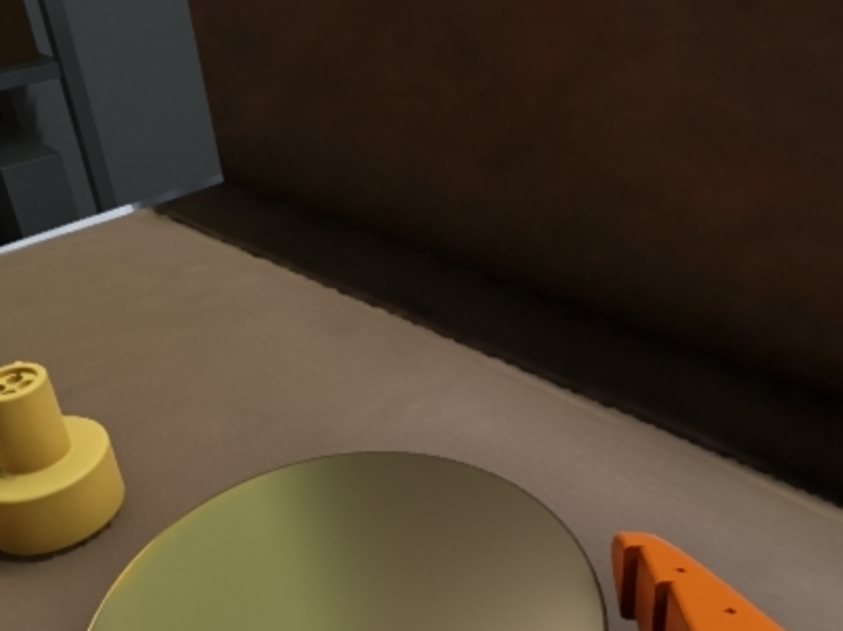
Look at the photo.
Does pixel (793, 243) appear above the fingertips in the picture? yep
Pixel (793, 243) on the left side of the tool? nope
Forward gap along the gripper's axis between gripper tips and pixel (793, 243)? roughly 6.2 cm
